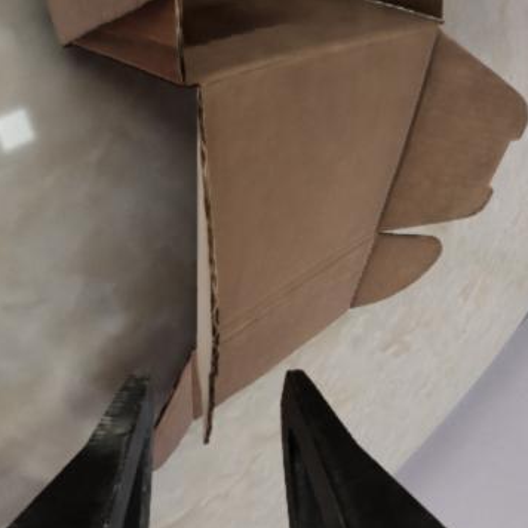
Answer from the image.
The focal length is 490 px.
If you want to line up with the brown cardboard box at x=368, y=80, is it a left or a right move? Right
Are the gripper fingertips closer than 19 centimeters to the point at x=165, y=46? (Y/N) Y
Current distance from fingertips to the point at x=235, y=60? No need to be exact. 8 centimeters
